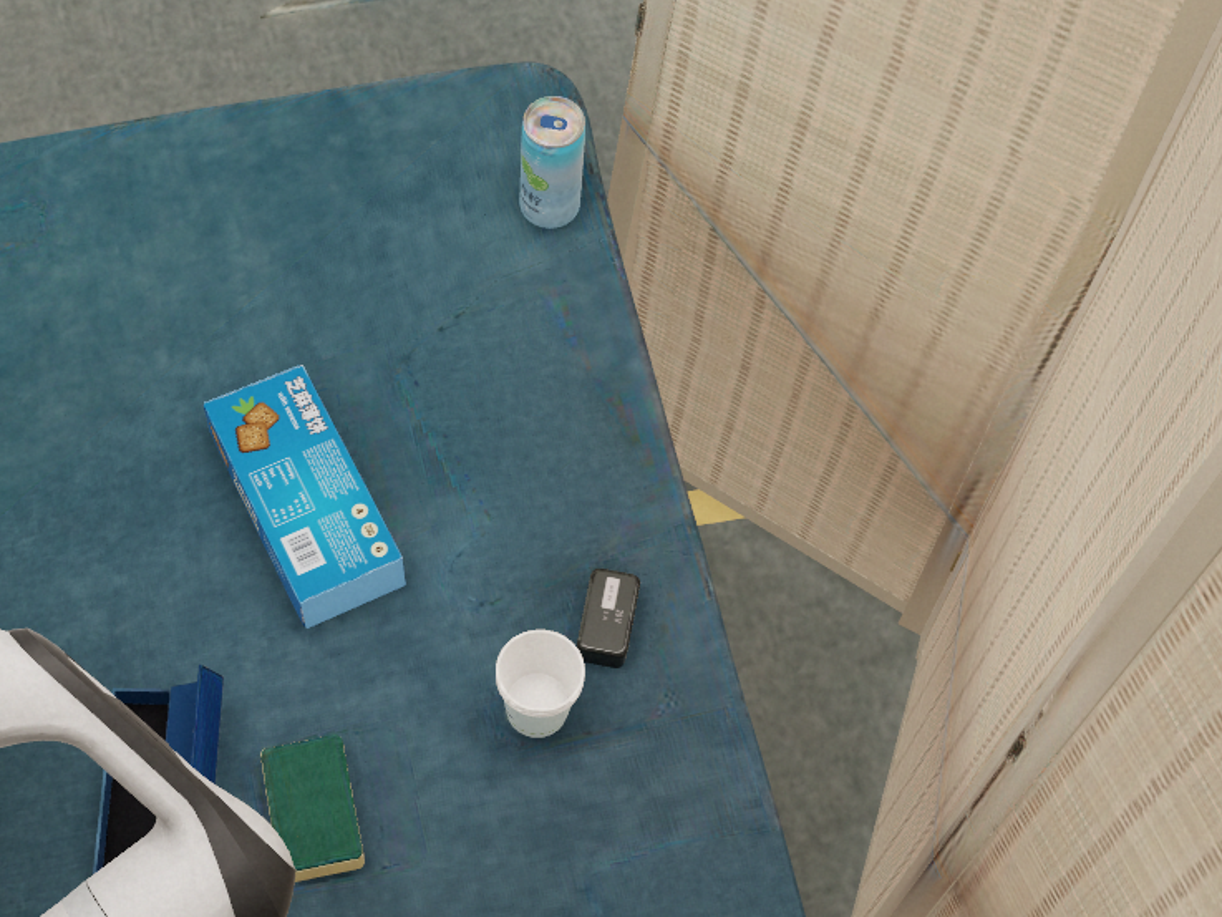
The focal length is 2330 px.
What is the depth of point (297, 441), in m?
2.041
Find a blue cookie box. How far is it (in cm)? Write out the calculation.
Location: (299, 458)
Opposite edges: (249, 384), (359, 604)
Apparent span = sqrt((359 - 249)^2 + (604 - 384)^2) = 246 px
True span: about 22.2 cm
Distance from the camera = focal length * true span / apparent span = 2330 * 22.2 / 246 = 210.3 cm
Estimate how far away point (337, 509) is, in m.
2.011
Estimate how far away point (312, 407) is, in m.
2.058
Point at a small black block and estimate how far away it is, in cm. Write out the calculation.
Location: (601, 617)
Opposite edges: (598, 664), (617, 572)
Apparent span = sqrt((617 - 598)^2 + (664 - 572)^2) = 94 px
True span: about 8.1 cm
Distance from the camera = focal length * true span / apparent span = 2330 * 8.1 / 94 = 200.8 cm
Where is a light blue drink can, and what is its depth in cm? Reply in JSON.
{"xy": [564, 158], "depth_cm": 210.0}
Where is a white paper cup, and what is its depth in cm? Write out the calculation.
Location: (543, 662)
Opposite edges: (496, 670), (585, 670)
Apparent span = 585 - 496 = 89 px
True span: about 7.3 cm
Distance from the camera = focal length * true span / apparent span = 2330 * 7.3 / 89 = 191.1 cm
